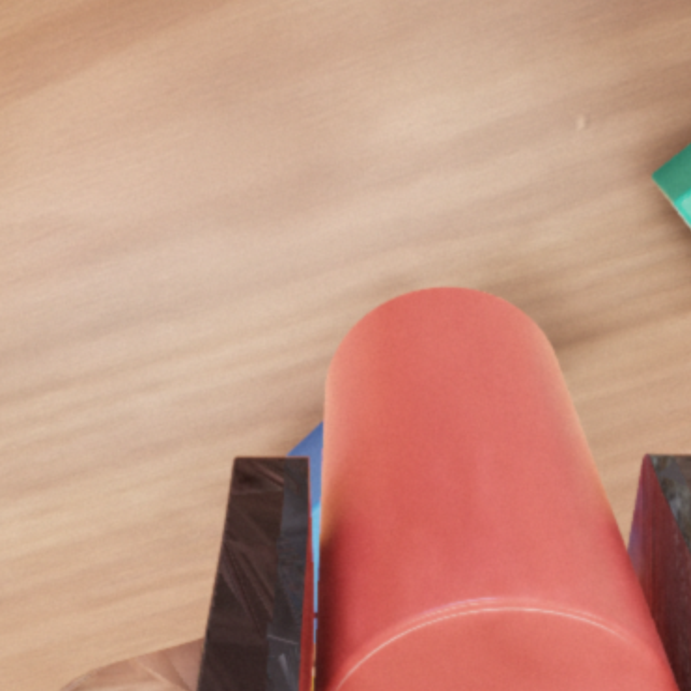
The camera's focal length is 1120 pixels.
Compare the depth of the spot at <527, 210> and the spot at <669, 510>. Which is farther? The spot at <527, 210>.
Range to the spot at <92, 103>? 19.0 cm.
Which of the spot at <591, 167> and the spot at <0, 628> is at the front, depth-wise? The spot at <591, 167>.
Find out if the spot at <141, 84> is farther than 9 cm from the camera Yes.
is the spot at <42, 417> closer than 28 cm to the camera Yes.
